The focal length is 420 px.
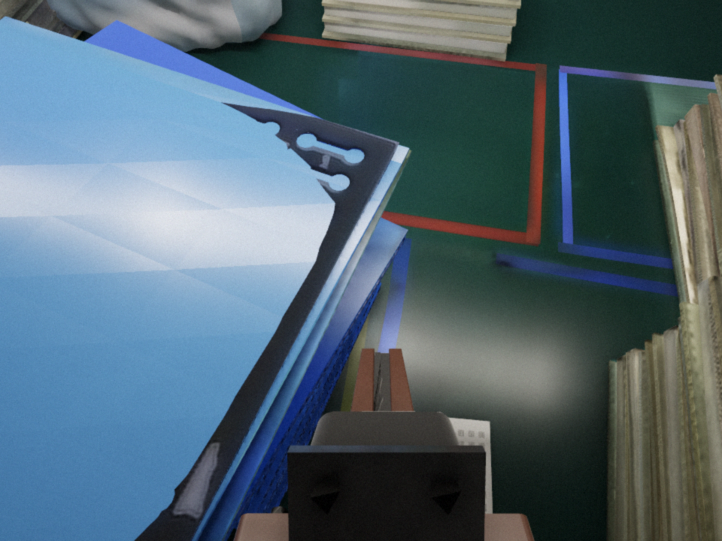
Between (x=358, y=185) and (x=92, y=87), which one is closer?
(x=358, y=185)

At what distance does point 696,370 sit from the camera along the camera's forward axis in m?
0.293

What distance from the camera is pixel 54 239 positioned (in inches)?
9.03

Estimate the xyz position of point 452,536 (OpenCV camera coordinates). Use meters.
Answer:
(0.013, 0.037, 0.057)

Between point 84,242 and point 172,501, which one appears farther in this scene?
point 84,242

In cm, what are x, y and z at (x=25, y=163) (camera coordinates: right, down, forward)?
(-19.7, -6.3, 25.4)

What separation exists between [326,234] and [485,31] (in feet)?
2.132

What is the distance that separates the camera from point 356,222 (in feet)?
0.769

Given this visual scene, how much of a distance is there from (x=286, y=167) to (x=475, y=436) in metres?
0.348

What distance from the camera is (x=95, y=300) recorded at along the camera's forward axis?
214 mm

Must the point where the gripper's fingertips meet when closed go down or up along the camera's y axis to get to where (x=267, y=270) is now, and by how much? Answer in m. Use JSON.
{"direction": "up", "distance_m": 0.039}

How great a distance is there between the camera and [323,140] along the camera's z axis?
0.865 feet

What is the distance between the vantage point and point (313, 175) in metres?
0.252

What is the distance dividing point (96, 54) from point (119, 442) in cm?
27.4

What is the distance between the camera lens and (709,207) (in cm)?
49.4

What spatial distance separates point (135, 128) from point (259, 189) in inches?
3.81

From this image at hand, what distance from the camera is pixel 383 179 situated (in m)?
0.250

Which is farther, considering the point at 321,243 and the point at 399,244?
the point at 399,244

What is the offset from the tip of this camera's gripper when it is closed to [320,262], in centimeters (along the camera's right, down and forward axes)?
(-2.9, -4.3, 7.7)

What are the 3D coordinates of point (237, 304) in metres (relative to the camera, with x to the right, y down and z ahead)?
(-0.062, 0.017, 0.214)

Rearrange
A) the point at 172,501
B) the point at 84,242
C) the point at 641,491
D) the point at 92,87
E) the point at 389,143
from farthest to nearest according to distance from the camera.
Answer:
the point at 641,491 > the point at 92,87 > the point at 389,143 > the point at 84,242 > the point at 172,501

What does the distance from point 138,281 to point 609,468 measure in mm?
467

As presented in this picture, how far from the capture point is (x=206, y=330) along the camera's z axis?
0.681 ft

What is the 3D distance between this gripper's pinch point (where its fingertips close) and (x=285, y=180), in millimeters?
148

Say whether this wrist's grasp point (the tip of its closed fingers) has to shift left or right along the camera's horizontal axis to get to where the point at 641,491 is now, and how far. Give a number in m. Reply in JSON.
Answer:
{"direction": "right", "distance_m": 0.247}

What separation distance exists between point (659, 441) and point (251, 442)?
0.352 metres

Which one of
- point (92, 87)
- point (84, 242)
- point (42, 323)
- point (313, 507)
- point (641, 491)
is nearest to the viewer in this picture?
point (313, 507)
